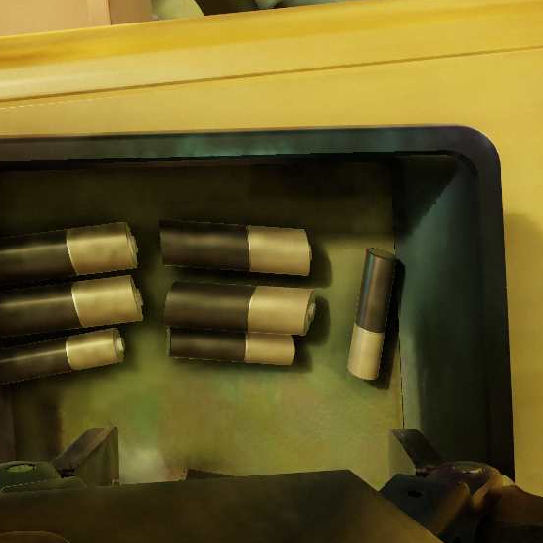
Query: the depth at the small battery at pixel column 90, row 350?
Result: Approximately 24 cm.
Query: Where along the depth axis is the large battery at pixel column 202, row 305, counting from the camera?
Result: The depth is 23 cm.
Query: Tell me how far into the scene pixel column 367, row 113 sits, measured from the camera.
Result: Roughly 25 cm from the viewpoint.
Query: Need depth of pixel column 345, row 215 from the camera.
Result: The depth is 24 cm.
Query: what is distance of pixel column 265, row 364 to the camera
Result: The depth is 25 cm.
